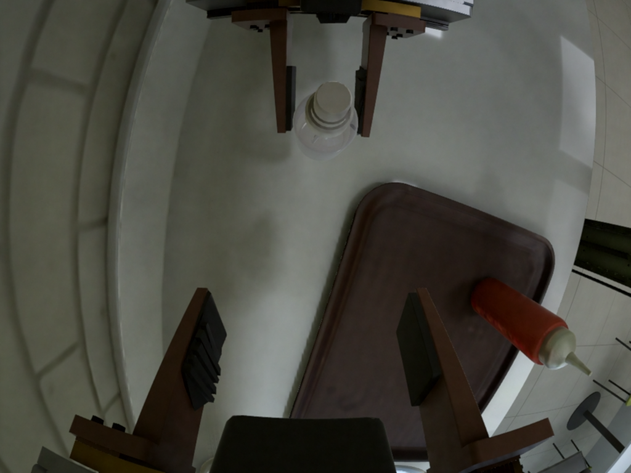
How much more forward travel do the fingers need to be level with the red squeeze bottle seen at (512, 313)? 3 inches
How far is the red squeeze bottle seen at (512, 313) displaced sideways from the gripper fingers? right 8 inches
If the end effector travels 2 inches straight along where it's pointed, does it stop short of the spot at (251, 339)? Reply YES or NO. YES
